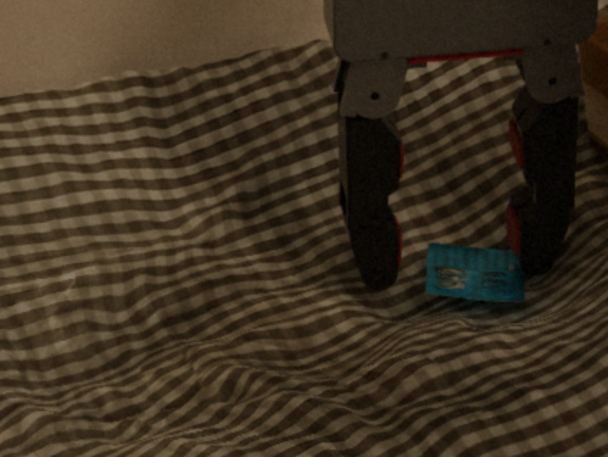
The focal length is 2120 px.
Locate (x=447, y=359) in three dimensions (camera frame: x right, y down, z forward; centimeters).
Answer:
(9.3, 8.5, 137.2)

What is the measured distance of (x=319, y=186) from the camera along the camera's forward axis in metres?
1.607

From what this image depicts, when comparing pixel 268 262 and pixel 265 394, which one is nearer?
pixel 265 394

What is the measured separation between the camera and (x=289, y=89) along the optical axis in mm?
1657

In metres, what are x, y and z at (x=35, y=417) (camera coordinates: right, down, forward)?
(-0.171, 0.120, 1.348)

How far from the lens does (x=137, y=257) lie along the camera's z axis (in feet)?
4.993

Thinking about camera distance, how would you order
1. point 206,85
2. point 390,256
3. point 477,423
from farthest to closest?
1. point 206,85
2. point 390,256
3. point 477,423

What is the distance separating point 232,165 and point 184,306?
0.485ft

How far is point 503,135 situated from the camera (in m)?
1.619

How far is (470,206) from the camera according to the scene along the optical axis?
1584 millimetres

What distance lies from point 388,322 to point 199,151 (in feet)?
0.727

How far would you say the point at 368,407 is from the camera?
134.9cm

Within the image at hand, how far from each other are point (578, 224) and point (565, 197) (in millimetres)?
76

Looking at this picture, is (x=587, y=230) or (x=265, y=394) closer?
(x=265, y=394)

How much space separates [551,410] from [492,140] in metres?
0.364

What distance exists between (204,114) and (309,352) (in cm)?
25.0

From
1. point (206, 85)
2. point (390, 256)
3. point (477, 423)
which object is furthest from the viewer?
point (206, 85)

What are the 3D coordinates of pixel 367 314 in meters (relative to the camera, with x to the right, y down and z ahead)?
(0.045, 0.060, 1.495)

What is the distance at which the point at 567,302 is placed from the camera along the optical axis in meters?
1.460

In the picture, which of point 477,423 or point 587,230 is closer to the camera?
point 477,423

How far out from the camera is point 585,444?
4.197 ft

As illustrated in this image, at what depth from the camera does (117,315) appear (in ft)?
4.892

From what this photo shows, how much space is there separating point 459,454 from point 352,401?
10.3cm
